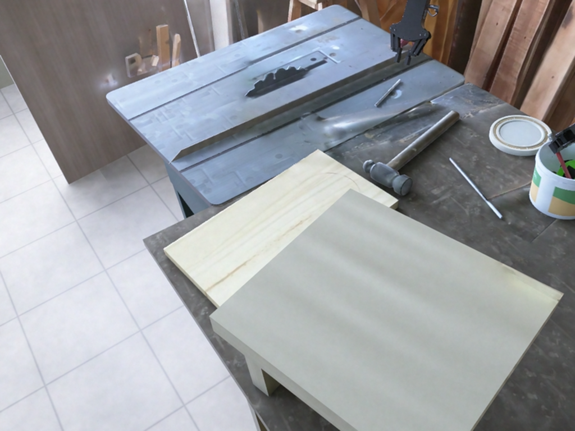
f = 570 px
the surface at column 17, row 420 / the hammer at column 384, row 174 distance (centimetres) = 146.0
the hammer at column 384, row 174 range from camera (centimetres) = 102.3
the surface at column 17, row 420 depth from viewpoint (centimetres) = 178.2
the surface at column 143, row 288 depth (centimetres) = 210.0
the surface at column 414, row 310 camera range (centimetres) = 64.3
